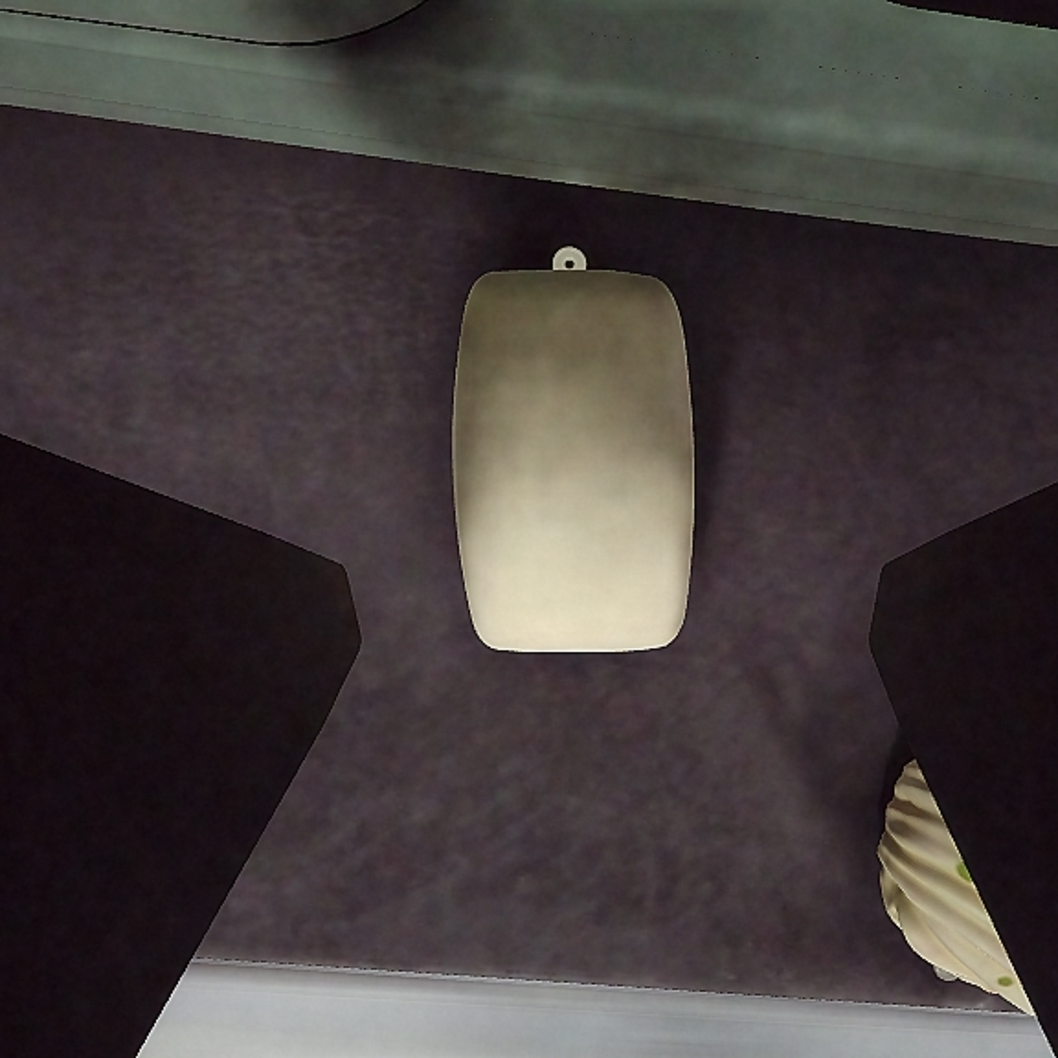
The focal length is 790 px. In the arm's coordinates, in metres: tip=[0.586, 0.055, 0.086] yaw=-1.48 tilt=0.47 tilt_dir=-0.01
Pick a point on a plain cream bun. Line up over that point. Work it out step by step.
Plain cream bun: pixel (550, 443)
Spot straight below the gripper: (612, 577)
Offset right in the picture ≈ -0.009 m
Offset up in the picture ≈ 0.019 m
Picture right, in the arm's axes = (cos(yaw), sin(yaw)) = (cos(-1.48), sin(-1.48)) = (0.091, -0.996)
Picture up, in the arm's axes = (-sin(yaw), cos(yaw)) = (0.996, 0.091)
Move = offset right * picture right + offset up * picture up = -0.009 * (0.091, -0.996) + 0.019 * (0.996, 0.091) = (0.018, 0.011) m
Goal = tip + move = (0.586, 0.055) + (0.018, 0.011) = (0.604, 0.066) m
Length of the move = sqrt(0.018^2 + 0.011^2) = 0.021 m
Lined up already (within 0.02 m)? 0.021 >= 0.02, so no
